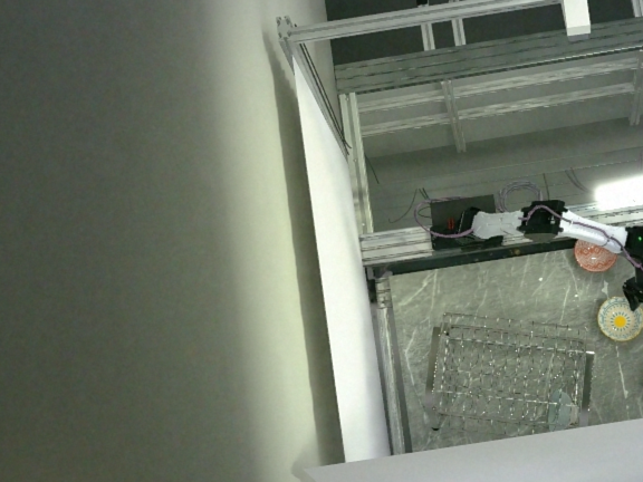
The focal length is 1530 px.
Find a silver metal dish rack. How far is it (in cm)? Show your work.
Pixel: (435, 349)
Endpoints: (427, 370), (591, 385)
Size in the image = sqrt((591 - 427)^2 + (385 - 370)^2) = 165 px
True size: about 40.0 cm
Depth = focal length * true size / size in the image = 1530 * 40.0 / 165 = 370.9 cm
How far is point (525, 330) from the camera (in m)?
4.162
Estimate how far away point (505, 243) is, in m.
4.225
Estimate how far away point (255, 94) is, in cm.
316.4
